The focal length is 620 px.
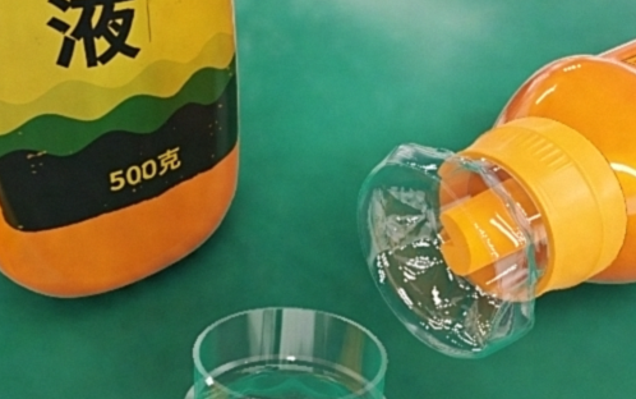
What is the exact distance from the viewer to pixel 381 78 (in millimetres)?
330

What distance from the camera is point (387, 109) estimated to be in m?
0.307

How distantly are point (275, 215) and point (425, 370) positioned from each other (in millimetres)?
83

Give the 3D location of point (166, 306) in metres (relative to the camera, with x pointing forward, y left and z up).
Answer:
(0.205, 0.050, -0.035)

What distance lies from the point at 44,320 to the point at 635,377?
187mm

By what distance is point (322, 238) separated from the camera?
235 millimetres

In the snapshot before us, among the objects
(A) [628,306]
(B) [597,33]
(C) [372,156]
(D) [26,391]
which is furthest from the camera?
(B) [597,33]

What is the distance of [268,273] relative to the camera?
0.219 meters

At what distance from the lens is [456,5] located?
412mm

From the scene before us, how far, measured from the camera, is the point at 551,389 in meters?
0.193

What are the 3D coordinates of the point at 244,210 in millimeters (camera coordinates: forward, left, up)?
(243, 29, -4)

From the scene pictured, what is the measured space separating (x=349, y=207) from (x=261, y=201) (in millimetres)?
35

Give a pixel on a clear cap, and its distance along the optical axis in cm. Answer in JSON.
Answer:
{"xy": [415, 223], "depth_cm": 17.9}

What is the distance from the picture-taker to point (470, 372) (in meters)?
0.195

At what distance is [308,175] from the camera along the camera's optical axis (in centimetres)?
26.3

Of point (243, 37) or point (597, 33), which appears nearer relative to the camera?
point (243, 37)

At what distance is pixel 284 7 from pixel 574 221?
268 millimetres

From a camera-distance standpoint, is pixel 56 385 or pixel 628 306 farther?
pixel 628 306
